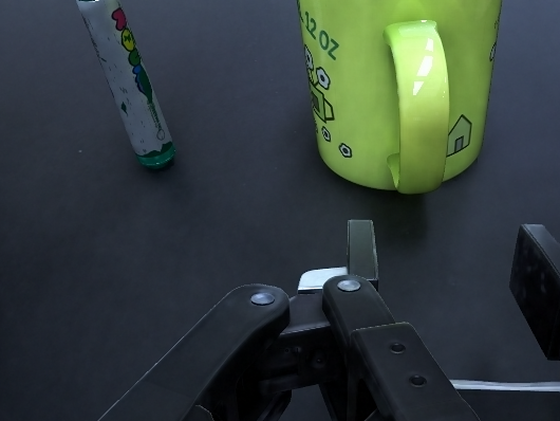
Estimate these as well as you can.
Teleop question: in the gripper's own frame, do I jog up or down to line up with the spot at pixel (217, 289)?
down
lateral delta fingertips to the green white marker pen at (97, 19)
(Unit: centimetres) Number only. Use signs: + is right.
-13.1
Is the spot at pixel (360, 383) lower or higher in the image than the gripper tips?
Lower
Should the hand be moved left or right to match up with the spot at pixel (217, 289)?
left
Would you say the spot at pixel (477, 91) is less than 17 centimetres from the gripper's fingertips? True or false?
True
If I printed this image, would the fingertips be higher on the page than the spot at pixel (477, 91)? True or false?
False
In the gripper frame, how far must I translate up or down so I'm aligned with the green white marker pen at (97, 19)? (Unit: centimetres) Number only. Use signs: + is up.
5.6
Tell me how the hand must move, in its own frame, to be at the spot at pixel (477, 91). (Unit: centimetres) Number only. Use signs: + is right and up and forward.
[2.7, 2.8, 9.5]
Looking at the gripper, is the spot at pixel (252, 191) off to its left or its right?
left
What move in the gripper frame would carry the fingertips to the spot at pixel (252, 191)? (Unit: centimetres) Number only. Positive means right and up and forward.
[-7.3, -2.2, 10.7]
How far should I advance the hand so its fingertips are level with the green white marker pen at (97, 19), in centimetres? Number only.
10.0
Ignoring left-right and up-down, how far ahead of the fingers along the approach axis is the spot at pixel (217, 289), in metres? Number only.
0.050
